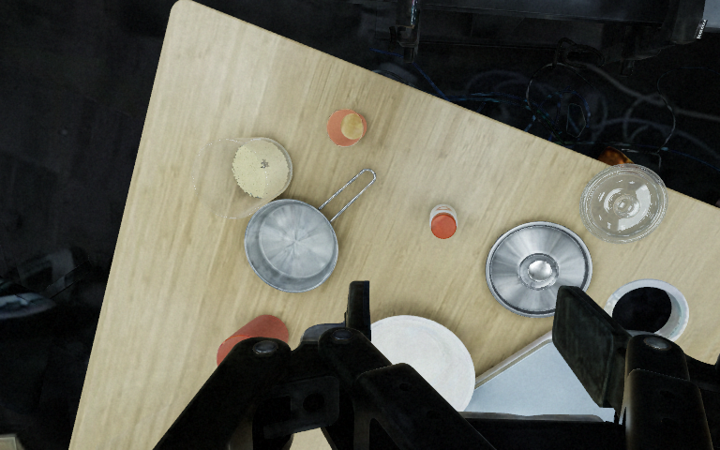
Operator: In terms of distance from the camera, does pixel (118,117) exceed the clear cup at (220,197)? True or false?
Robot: true
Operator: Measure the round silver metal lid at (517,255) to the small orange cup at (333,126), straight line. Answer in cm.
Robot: 26.2 cm
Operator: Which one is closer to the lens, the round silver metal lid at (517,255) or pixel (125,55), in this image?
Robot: the round silver metal lid at (517,255)
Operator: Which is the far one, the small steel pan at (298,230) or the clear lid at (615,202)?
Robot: the small steel pan
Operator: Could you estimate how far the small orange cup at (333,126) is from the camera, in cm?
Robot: 52.9 cm
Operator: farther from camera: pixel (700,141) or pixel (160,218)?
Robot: pixel (700,141)
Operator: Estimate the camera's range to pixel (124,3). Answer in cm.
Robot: 132.3 cm
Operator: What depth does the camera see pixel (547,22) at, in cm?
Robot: 109.8 cm
